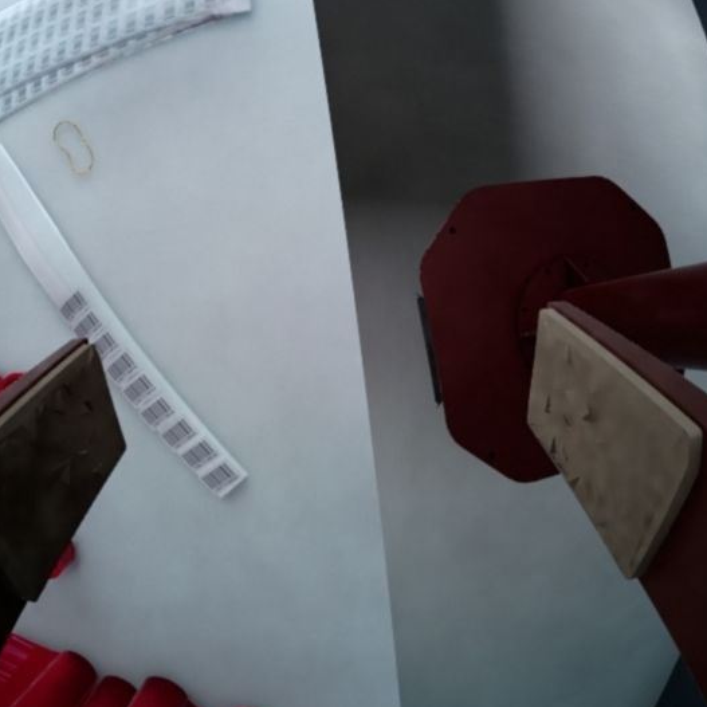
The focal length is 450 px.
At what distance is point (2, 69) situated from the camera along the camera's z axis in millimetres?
241

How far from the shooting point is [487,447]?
776 millimetres

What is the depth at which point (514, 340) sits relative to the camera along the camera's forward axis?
769 millimetres

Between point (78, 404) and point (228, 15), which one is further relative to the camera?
point (228, 15)

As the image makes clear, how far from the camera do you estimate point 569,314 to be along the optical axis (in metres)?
0.06

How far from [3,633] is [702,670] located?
80 mm

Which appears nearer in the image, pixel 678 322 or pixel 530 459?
pixel 678 322

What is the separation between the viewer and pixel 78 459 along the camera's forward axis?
0.195 ft

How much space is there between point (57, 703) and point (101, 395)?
34.0 centimetres

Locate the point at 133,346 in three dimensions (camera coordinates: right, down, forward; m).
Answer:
(-0.137, -0.003, 0.254)

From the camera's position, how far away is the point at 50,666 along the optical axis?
0.24 metres

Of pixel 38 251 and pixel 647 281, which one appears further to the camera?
pixel 647 281

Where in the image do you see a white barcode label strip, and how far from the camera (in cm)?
[23,223], 24.6 cm

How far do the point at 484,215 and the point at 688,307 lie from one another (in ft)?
1.45

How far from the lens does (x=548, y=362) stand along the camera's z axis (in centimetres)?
6.7

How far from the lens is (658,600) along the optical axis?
39 mm

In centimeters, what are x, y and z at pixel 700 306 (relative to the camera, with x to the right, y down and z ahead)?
(36.2, -4.5, 36.5)

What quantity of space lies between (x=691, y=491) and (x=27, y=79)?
431mm
